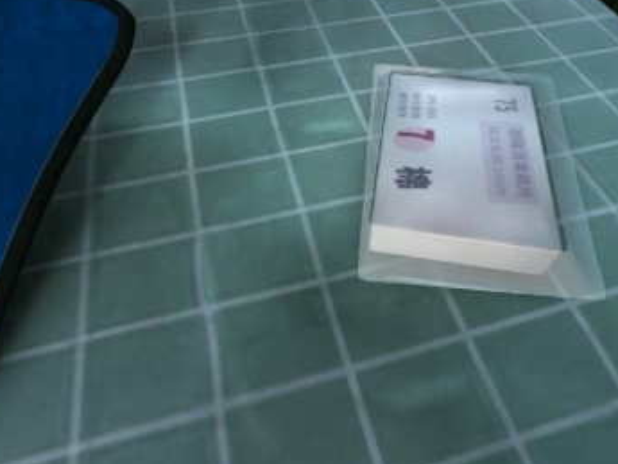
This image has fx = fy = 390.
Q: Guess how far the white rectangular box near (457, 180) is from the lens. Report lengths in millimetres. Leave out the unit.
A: 161
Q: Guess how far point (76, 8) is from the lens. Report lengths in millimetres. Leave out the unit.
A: 193
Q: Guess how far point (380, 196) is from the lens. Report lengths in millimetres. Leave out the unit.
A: 159
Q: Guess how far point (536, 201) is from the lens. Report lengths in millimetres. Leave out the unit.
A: 152
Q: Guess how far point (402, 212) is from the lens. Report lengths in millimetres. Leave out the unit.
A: 153
